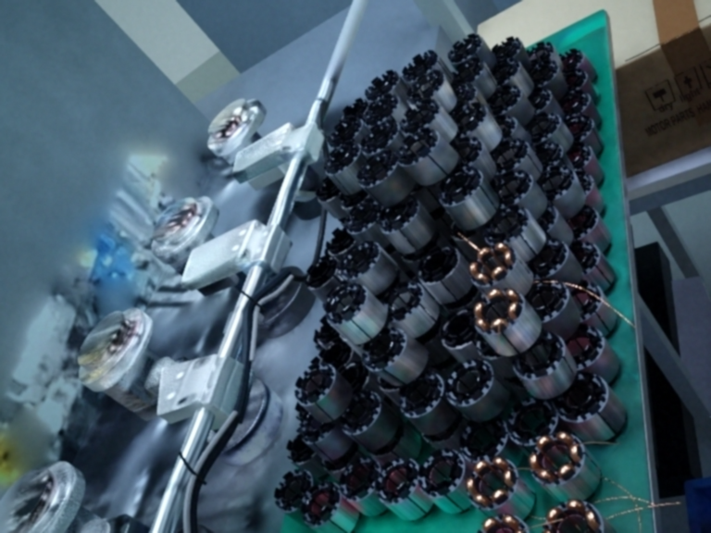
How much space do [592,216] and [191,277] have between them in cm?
35.3

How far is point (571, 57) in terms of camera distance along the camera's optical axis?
781mm

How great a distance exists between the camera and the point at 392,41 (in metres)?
1.227

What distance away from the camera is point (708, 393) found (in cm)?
136.8

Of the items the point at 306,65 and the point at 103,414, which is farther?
the point at 306,65

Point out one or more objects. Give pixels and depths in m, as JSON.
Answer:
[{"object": "copper wound stator", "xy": [509, 268], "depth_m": 0.520}]

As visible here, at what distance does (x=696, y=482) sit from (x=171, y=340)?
874mm

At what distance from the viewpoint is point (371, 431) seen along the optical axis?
559mm

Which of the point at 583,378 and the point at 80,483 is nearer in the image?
the point at 583,378

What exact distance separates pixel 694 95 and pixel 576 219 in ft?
1.334

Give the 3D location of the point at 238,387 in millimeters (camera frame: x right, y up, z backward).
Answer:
(-88, -91, -571)

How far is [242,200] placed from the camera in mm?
1178

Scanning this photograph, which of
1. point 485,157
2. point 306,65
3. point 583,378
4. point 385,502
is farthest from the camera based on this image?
point 306,65

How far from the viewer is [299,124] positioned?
48.73 inches

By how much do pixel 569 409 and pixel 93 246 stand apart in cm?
79.6

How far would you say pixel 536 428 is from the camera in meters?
0.500

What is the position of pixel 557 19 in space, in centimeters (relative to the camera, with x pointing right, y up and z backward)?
(28.5, 34.7, -106.7)

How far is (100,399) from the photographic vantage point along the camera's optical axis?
1019 millimetres
